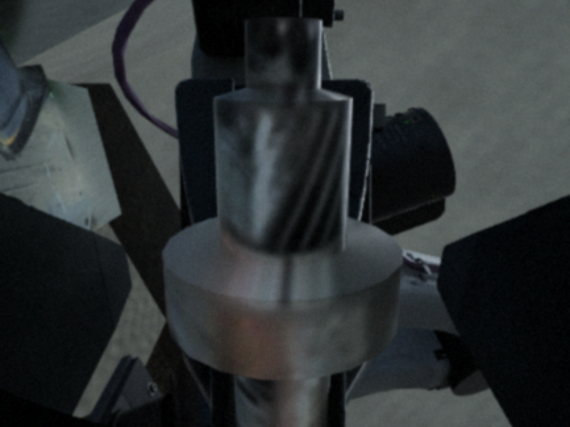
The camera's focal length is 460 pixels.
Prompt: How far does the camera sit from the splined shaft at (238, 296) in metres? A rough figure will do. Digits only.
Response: 0.07

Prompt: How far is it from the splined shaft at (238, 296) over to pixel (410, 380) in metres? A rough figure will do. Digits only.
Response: 0.44

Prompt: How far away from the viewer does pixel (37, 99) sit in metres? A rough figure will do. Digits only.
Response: 0.78

